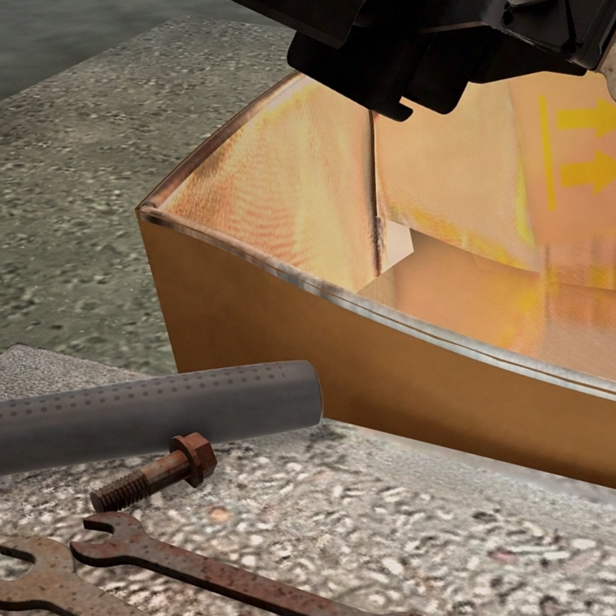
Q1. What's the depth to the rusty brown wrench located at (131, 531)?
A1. 399 mm.

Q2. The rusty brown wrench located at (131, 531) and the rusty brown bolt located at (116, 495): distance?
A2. 16 mm.

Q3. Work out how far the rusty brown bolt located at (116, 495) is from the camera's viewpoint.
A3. 410 mm.

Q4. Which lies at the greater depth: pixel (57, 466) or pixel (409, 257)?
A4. Pixel (409, 257).

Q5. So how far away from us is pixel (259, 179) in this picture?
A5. 636 mm.

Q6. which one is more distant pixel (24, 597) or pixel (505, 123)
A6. Pixel (505, 123).

